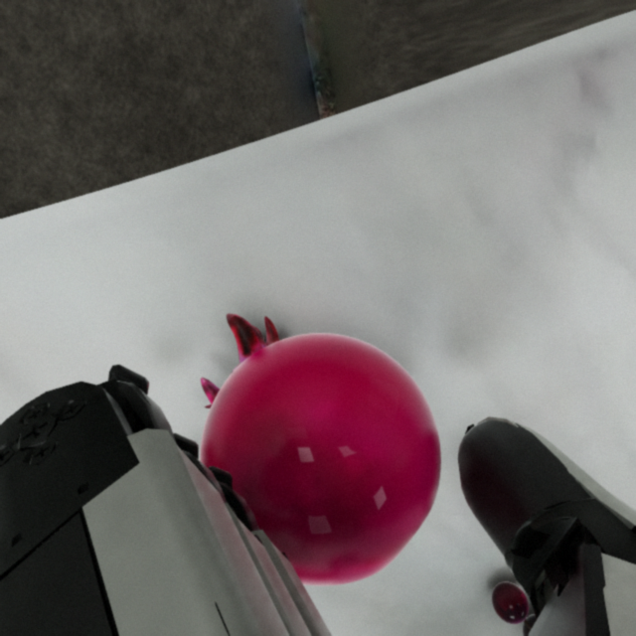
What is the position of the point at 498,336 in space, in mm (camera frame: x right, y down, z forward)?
(76, 8, 161)

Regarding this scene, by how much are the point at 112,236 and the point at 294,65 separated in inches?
30.48

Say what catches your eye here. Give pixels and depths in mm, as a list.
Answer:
- pink pomegranate (339, 435): 94 mm

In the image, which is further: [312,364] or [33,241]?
[33,241]

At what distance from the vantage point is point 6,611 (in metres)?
0.029

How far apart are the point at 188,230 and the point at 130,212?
0.85 inches

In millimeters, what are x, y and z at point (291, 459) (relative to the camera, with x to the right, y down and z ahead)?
(-6, 35, 93)

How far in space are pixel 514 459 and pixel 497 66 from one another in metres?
0.129

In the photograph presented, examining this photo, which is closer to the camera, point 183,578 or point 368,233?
point 183,578

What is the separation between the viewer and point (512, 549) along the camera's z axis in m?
0.096

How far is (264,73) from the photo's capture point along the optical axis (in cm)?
76.0

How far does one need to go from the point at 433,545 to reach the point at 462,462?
0.103m

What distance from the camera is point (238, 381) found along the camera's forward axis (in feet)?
0.372

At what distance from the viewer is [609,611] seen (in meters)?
0.065

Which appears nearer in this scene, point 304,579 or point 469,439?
point 304,579

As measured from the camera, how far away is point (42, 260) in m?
0.146

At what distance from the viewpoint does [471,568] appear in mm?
201

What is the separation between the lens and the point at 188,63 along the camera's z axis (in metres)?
0.751
